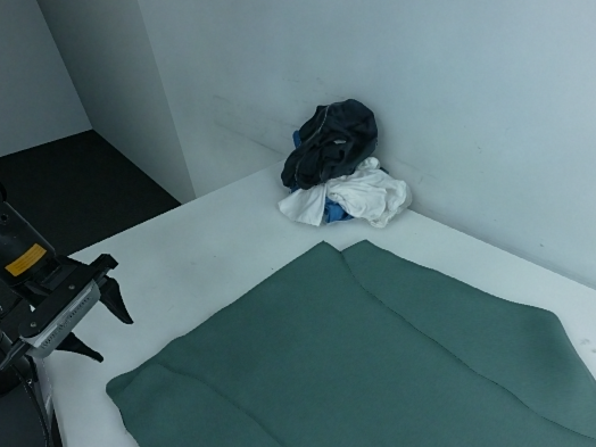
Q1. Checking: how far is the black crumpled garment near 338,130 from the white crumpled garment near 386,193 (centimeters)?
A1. 18.8

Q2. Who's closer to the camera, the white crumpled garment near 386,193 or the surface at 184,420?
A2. surface at 184,420

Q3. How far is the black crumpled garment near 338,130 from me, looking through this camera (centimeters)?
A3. 86.7

